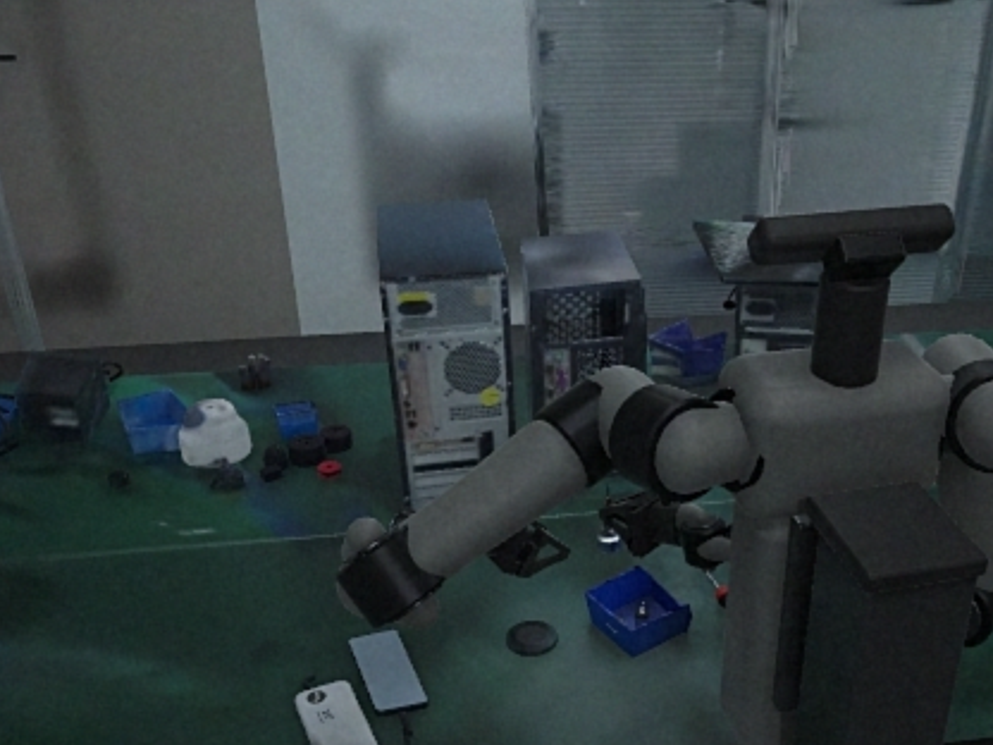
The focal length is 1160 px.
Looking at the picture, what's the actual width of the blue parts bin at [667, 617] (m)?

The estimated width of the blue parts bin at [667, 617] is 0.11 meters.

How far are the grey box at [619, 280] and the blue parts bin at [667, 617] from each other (m)?

The straight-line distance between the grey box at [619, 280] and the blue parts bin at [667, 617] is 0.55 meters.

Could you tell me how far apart the white power bank at [328, 729] and the grey computer case at [416, 247] really are (m)?

The grey computer case at [416, 247] lies at a distance from the white power bank at [328, 729] of about 0.74 meters.

